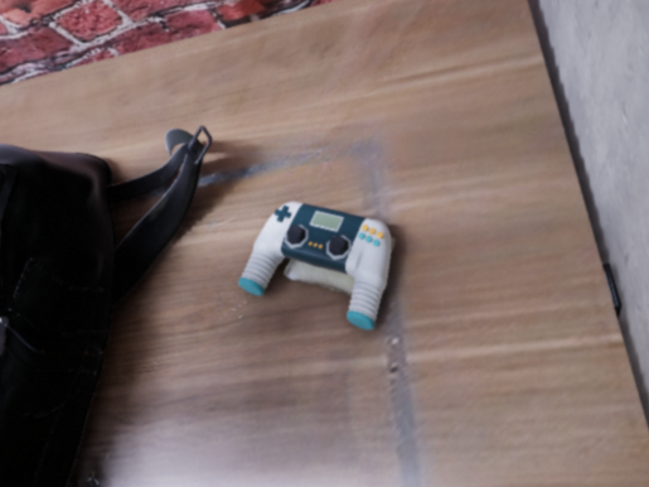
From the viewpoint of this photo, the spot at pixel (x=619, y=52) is 17.2 inches away.
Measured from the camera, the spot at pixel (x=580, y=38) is 21.6 inches away.
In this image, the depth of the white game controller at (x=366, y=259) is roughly 22.0 inches.
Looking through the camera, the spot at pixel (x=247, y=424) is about 22.1 inches away.
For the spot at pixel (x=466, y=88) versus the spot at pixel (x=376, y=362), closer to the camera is the spot at pixel (x=376, y=362).
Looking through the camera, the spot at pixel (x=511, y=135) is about 24.5 inches away.
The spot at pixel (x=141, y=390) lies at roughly 24.1 inches from the camera.
